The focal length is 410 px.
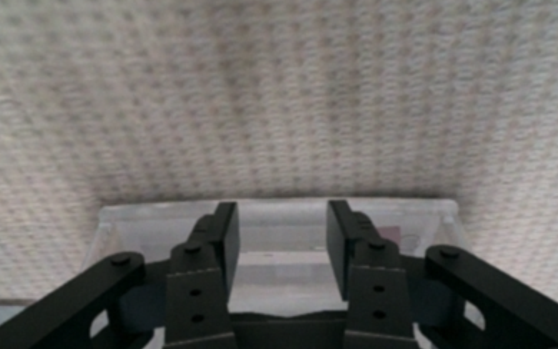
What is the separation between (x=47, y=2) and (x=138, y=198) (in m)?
0.111

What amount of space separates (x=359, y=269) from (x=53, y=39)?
0.532 feet

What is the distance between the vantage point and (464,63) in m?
0.188

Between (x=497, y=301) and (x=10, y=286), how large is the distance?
1.065 feet

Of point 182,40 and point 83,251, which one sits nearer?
point 182,40

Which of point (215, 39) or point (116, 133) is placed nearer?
point (215, 39)

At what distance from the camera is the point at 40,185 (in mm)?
230

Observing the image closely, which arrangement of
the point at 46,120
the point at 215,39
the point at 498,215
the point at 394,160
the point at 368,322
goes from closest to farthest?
the point at 368,322, the point at 215,39, the point at 46,120, the point at 394,160, the point at 498,215

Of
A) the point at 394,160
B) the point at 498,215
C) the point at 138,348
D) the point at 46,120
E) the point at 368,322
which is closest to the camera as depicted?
the point at 368,322

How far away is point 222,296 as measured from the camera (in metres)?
0.084

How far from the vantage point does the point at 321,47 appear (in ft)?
0.591

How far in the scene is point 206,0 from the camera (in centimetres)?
16.6

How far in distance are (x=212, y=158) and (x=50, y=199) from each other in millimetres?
102

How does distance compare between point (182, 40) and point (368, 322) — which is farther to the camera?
point (182, 40)

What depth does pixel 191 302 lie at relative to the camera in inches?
3.23

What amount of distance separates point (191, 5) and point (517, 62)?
14.7cm

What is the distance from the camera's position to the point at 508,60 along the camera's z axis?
0.187 meters

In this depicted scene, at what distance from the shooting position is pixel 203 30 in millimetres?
174

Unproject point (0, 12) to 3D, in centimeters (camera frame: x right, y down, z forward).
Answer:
(-11.4, -6.6, 16.8)

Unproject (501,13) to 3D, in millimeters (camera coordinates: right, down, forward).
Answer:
(93, -67, 172)

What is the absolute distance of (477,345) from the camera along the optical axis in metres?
0.103

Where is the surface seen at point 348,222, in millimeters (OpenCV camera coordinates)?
(23, 16, 133)

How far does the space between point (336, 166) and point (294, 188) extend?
0.093ft
